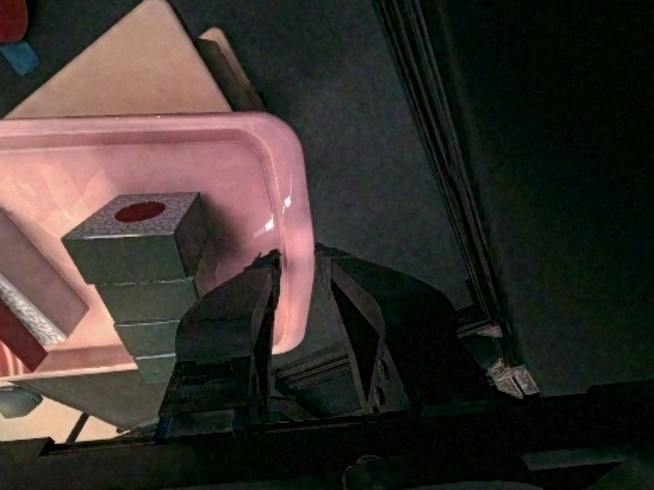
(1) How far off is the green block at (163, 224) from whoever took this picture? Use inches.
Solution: It's roughly 3 inches from the lens.
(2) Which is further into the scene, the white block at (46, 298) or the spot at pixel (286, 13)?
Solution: Farther: the spot at pixel (286, 13)
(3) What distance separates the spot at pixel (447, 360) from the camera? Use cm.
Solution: The spot at pixel (447, 360) sits about 7 centimetres away.
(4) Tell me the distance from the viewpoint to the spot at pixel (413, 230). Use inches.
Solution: 12 inches.
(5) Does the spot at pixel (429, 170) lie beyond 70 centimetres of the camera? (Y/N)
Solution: N
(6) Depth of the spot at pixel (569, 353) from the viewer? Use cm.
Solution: Approximately 28 centimetres.
